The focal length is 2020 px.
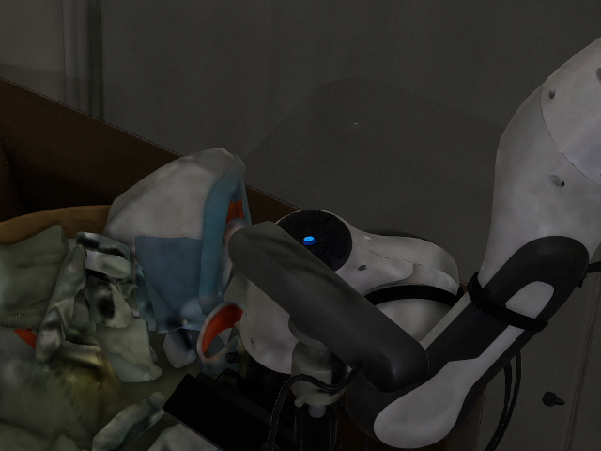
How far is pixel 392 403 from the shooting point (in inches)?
62.44

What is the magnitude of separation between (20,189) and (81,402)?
470 mm

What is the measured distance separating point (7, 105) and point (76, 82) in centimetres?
36.1

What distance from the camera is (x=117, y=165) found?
2260 mm

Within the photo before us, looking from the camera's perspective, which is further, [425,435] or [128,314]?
[128,314]

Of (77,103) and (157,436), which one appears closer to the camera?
(157,436)

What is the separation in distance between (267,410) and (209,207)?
329 mm

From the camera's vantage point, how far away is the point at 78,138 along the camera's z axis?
2293 millimetres

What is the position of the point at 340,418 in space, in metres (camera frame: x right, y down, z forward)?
(0.044, 0.213, 2.229)

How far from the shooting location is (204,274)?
6.478 feet

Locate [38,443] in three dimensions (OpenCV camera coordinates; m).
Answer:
(-0.243, 0.202, 1.875)

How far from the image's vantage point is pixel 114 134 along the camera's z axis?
2.303 meters

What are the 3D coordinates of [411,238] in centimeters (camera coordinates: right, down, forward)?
(9.2, 1.0, 166.7)

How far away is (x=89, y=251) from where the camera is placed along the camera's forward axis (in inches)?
77.70

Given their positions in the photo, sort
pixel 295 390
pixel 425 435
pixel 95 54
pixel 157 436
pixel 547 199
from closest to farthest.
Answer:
pixel 295 390 → pixel 547 199 → pixel 425 435 → pixel 157 436 → pixel 95 54

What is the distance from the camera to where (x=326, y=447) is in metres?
1.382

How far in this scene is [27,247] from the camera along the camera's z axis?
202.1 cm

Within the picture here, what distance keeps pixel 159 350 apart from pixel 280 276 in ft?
2.168

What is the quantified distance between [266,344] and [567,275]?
0.947 feet

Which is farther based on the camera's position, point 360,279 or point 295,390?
point 360,279

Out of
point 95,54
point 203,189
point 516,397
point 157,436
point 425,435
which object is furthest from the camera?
point 95,54

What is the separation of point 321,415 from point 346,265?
22.6 cm

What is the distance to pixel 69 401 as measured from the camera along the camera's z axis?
1.903 meters
